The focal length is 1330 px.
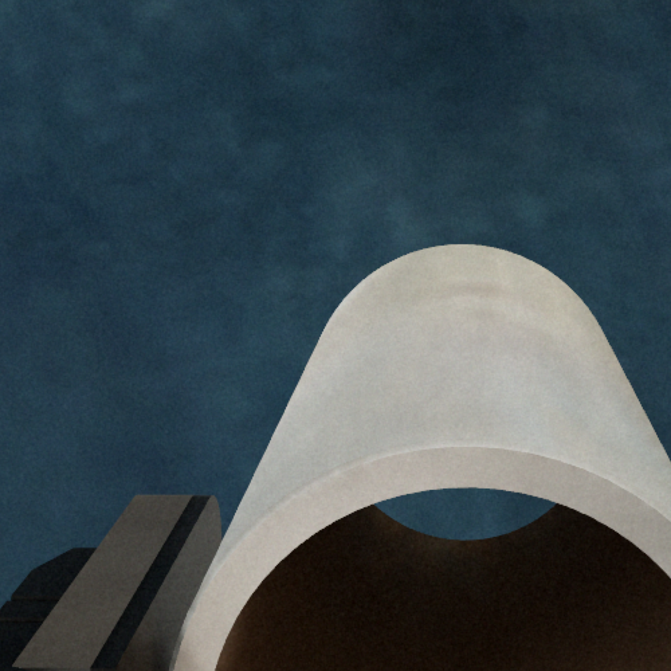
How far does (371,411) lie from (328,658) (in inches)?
1.84

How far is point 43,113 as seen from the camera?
0.312 meters

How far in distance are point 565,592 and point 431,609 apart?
0.018 meters

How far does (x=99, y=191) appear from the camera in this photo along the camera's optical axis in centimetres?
31.5

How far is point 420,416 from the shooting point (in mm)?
99

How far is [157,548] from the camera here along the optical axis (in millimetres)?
105

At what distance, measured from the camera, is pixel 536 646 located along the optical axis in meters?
0.155

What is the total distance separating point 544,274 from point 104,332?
166 mm

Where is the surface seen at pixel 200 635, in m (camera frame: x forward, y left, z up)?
(0.096, 0.010, -0.021)

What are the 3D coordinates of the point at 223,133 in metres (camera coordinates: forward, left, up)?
(0.309, 0.025, 0.046)

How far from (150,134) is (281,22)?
4.0 centimetres

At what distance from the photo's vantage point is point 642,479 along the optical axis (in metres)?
0.095

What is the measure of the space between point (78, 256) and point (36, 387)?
0.110 feet

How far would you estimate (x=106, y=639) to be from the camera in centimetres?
8.9

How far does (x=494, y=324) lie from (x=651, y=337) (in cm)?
18.7

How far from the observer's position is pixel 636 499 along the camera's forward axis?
0.091 meters

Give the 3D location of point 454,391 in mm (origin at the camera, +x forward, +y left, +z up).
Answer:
(105, -9, -4)

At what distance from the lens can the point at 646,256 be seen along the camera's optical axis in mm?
306
